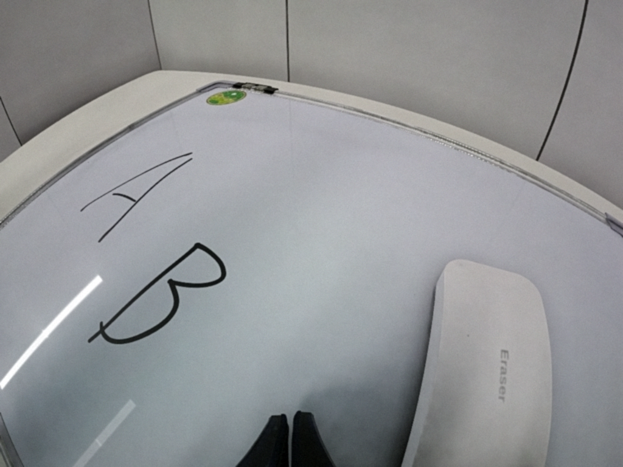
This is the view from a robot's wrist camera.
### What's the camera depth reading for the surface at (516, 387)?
8.4 cm.

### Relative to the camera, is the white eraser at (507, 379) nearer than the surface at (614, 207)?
Yep.

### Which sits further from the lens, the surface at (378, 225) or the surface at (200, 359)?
The surface at (378, 225).

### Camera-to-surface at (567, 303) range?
13.9 cm.

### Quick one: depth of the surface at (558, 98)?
24.1 cm.

